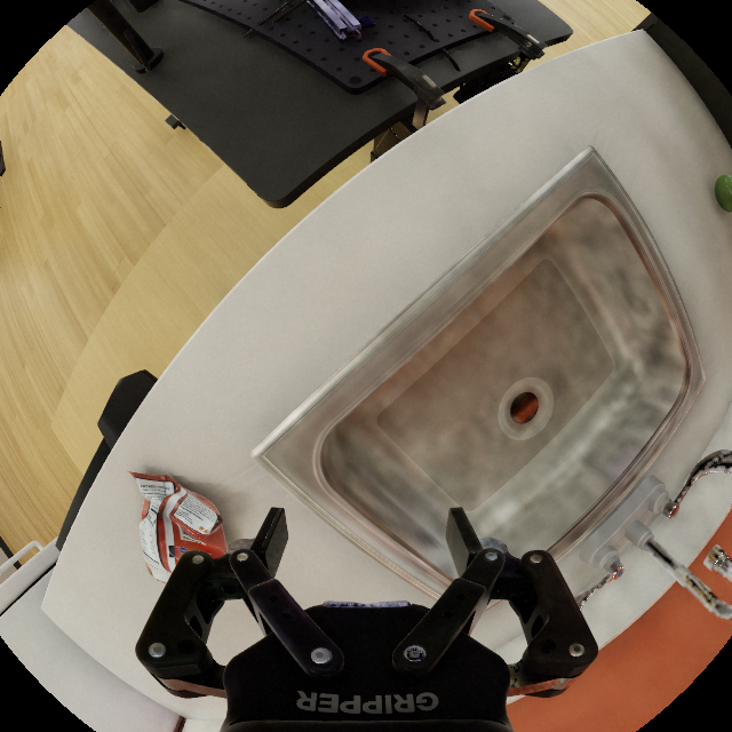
<question>How far should the hand move laterally to line up with the faucet spout seen at <662, 559>?
(A) left: 0.34 meters
(B) right: 0.34 meters</question>
<answer>B</answer>
<question>How far should the hand move laterally to line up with the faucet handle seen at <670, 512>?
(A) left: 0.37 meters
(B) right: 0.37 meters</question>
<answer>B</answer>
<question>How far should the hand move laterally to line up with the spot at <456, 157>?
(A) right: 0.08 meters
(B) left: 0.08 meters</question>
<answer>A</answer>
